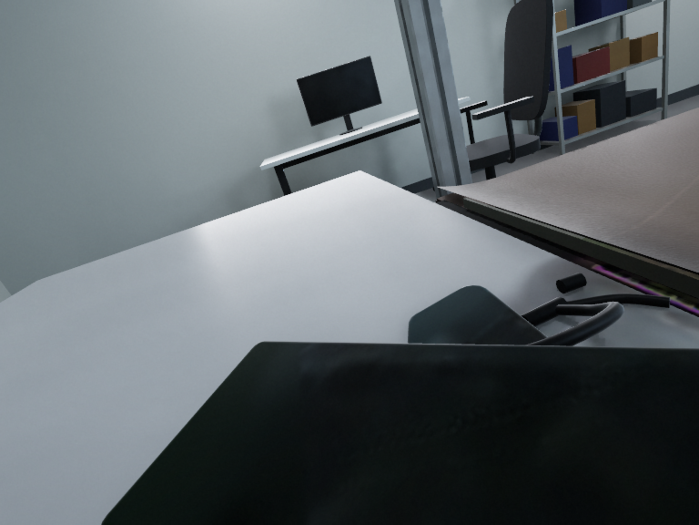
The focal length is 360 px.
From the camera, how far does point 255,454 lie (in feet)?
0.306

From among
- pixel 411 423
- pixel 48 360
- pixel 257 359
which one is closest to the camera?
pixel 411 423

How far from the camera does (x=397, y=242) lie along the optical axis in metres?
0.351

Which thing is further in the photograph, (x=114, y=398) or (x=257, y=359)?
(x=114, y=398)

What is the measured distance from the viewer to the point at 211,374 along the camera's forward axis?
237mm

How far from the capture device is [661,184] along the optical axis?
298 millimetres

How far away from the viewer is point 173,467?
0.098 m

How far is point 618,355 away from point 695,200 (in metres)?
0.259

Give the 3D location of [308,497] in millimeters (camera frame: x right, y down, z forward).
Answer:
(-9, 50, 78)

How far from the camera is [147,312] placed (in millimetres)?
385

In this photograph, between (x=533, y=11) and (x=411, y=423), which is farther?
(x=533, y=11)

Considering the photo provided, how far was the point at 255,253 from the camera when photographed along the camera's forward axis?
1.525 feet

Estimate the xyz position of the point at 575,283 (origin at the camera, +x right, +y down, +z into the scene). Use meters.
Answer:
(0.124, 0.012, 0.199)

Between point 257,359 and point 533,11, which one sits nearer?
point 257,359

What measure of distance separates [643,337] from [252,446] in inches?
6.59

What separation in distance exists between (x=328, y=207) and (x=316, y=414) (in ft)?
1.647

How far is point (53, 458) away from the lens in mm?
207

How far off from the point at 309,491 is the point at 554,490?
0.048 m

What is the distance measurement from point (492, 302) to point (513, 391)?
0.372 feet

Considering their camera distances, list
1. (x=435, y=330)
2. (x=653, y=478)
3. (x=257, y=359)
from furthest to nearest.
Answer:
(x=435, y=330) > (x=257, y=359) > (x=653, y=478)

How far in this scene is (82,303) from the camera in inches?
19.70

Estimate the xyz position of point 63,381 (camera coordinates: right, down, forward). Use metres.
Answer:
(-0.231, 0.096, 0.294)

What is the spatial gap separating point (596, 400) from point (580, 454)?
0.015 meters
